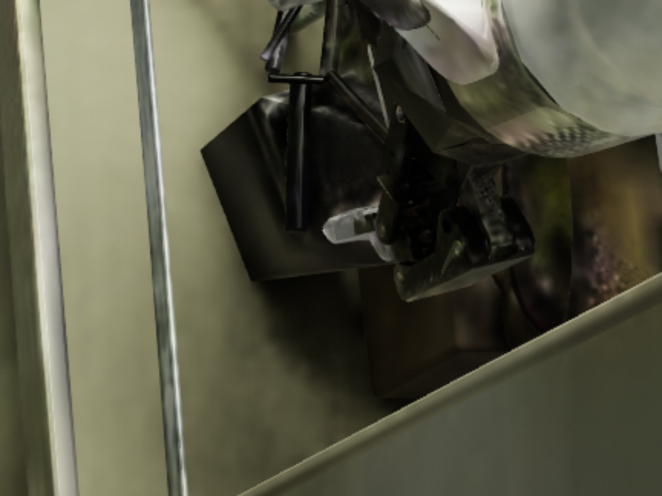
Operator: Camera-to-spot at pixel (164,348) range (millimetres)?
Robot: That's 861 mm.
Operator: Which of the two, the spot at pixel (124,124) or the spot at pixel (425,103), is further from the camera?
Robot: My answer is the spot at pixel (124,124).
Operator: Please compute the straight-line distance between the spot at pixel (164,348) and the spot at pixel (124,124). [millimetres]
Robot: Around 280 mm.
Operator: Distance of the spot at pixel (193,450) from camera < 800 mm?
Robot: No
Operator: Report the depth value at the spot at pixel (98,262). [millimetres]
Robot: About 1102 mm.
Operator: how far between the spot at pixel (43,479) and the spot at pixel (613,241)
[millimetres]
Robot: Straight line: 284 mm.
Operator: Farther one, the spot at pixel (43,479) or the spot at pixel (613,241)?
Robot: The spot at pixel (613,241) is farther.
